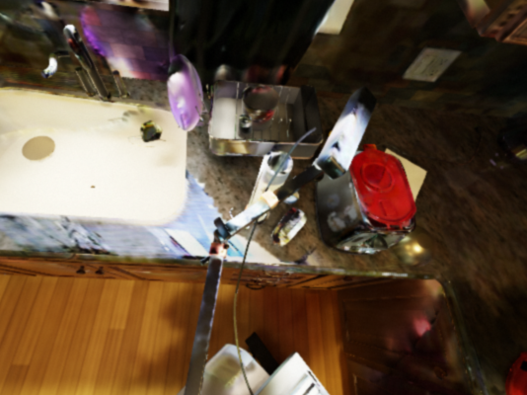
The estimate for the length of the red lid at pixel (378, 180) is 203 mm.
Out of the blender at pixel (511, 143) and the red lid at pixel (378, 180), the one further from the camera is the blender.
